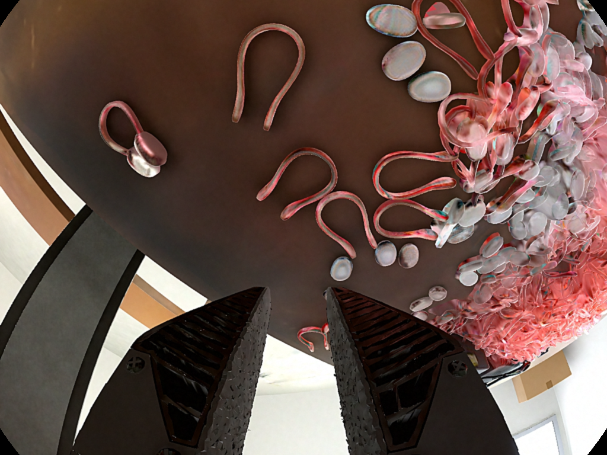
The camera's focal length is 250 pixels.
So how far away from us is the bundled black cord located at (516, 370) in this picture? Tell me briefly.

From the lens, the bundled black cord located at (516, 370) is about 20.3 cm away.

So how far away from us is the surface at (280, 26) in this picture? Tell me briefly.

From the lens, the surface at (280, 26) is about 6.1 cm away.

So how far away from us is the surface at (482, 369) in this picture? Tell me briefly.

From the lens, the surface at (482, 369) is about 18.3 cm away.

